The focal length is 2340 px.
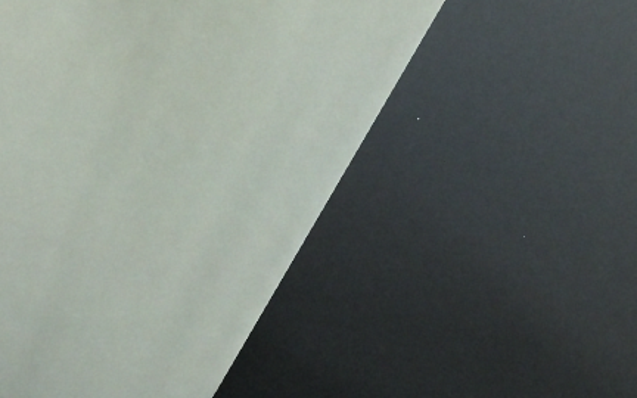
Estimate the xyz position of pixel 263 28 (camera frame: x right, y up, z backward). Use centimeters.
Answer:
(-0.7, 2.2, -29.8)

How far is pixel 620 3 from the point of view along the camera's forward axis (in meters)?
0.554

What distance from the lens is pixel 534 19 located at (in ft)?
1.732

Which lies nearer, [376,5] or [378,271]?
[376,5]

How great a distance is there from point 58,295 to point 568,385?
0.369 ft

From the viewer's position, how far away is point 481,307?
413 millimetres

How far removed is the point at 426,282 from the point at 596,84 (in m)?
0.112

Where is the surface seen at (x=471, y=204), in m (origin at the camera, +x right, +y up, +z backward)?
(0.029, -0.001, -0.444)

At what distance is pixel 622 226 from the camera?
1.504 ft

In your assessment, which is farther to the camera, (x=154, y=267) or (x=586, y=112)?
(x=586, y=112)

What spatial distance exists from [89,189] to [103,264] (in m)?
0.013

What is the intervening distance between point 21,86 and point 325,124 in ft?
0.134

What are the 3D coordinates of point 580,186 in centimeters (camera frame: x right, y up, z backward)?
(5.2, 0.2, -46.6)

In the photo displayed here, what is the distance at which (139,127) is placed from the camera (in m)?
0.306

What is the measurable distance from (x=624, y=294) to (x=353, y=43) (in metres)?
0.145

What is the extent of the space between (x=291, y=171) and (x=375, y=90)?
16mm

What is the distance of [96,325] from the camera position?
0.327 metres

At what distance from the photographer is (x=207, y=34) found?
0.297 metres

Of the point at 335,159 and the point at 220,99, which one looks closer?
the point at 220,99

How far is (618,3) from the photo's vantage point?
0.554 meters

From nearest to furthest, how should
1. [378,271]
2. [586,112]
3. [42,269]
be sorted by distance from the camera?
[42,269]
[378,271]
[586,112]

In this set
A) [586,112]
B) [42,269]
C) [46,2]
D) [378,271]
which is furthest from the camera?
[586,112]

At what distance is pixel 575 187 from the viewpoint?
465 mm
